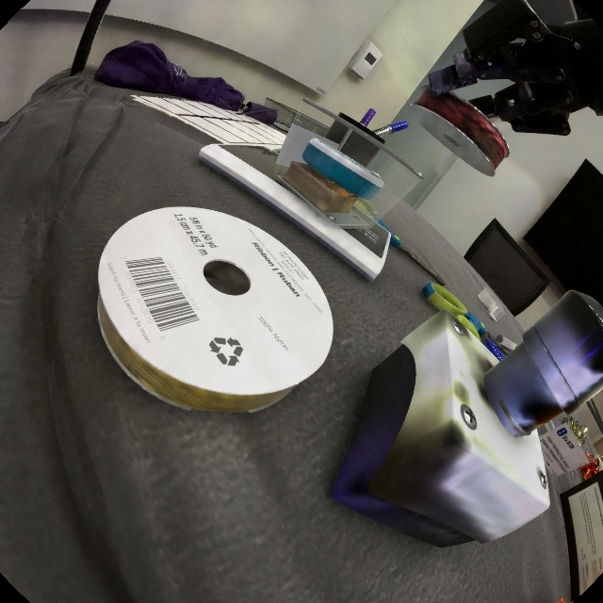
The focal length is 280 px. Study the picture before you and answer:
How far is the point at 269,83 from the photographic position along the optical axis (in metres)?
0.60

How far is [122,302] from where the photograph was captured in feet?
0.24

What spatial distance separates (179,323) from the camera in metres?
0.08

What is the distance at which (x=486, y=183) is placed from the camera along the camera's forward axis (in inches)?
59.21

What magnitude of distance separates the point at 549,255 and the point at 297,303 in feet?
6.17

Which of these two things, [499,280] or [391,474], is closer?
[391,474]

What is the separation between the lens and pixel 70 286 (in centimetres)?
8.4

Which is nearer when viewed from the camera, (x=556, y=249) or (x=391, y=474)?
(x=391, y=474)

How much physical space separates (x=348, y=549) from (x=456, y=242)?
2.04 m

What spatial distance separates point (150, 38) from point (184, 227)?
25.26 inches

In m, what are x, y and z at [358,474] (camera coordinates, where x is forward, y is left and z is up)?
(0.079, -0.019, -0.057)

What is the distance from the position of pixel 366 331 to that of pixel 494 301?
40.3 cm

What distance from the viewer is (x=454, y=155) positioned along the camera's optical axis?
162.0cm

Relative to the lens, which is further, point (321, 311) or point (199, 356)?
point (321, 311)

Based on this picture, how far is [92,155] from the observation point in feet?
0.44

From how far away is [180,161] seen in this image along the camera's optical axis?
0.684ft

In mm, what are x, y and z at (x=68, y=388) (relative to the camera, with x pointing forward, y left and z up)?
(58, 67, -25)
